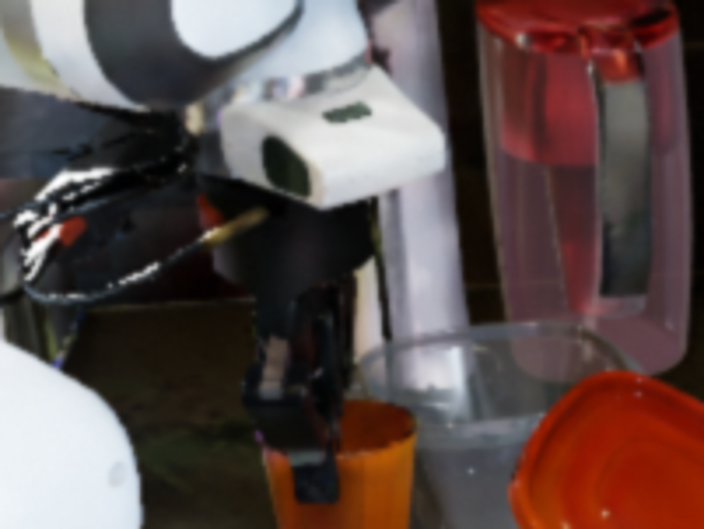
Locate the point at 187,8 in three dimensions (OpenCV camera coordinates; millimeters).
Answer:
(-61, -96, 691)

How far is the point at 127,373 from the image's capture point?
4.501 ft

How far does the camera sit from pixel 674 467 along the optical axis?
38.17 inches

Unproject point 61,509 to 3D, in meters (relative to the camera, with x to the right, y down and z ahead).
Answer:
(-0.073, 0.062, 0.474)

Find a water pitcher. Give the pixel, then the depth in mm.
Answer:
(551,124), 1188 mm

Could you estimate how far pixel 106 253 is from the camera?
1.50 metres

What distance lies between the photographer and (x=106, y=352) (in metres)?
1.42

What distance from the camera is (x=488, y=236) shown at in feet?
4.84

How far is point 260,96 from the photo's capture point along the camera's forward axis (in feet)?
2.56

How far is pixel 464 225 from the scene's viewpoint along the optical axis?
1.47 m

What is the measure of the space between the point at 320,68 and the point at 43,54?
12.8cm

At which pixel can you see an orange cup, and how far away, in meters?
(376, 457), 0.901 meters

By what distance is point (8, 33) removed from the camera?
707 millimetres
